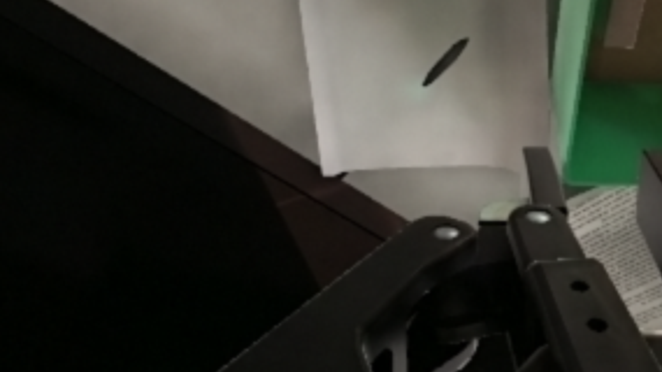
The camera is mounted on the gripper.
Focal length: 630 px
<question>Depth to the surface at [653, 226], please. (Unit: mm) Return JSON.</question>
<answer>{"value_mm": 141}</answer>
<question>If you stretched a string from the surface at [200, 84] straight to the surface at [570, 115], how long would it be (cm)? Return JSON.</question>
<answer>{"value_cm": 17}</answer>
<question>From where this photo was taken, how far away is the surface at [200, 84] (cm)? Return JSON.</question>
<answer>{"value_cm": 31}</answer>
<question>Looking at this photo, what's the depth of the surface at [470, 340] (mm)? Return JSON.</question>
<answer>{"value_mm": 124}</answer>
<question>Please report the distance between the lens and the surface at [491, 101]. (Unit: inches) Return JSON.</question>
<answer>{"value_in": 10}</answer>
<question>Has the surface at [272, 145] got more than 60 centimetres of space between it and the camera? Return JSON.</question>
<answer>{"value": false}</answer>
